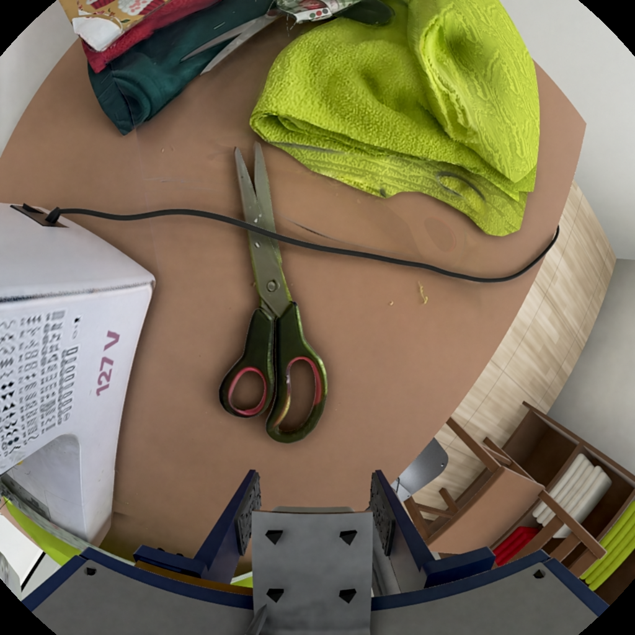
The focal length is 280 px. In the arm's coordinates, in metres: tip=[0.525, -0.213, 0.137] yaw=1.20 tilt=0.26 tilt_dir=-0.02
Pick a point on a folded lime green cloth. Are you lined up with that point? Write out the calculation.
Folded lime green cloth: pixel (378, 127)
Where the gripper would land: (307, 426)
Gap right in the picture ≈ 0.053 m
Gap up in the picture ≈ 0.236 m
Picture right, in the arm's axes = (cos(yaw), sin(yaw)) = (cos(1.20), sin(1.20)) = (0.362, 0.932)
Picture up, in the arm's axes = (-sin(yaw), cos(yaw)) = (-0.932, 0.362)
Move = gap right * picture right + gap up * picture up = 0.053 * (0.362, 0.932) + 0.236 * (-0.932, 0.362) = (-0.201, 0.135) m
New position = tip + move = (0.525, -0.213) + (-0.201, 0.135) = (0.324, -0.078) m
Distance to move = sqrt((-0.201)^2 + 0.135^2) = 0.242 m
Lined up (within 0.02 m)? 0.242 >= 0.02, so no
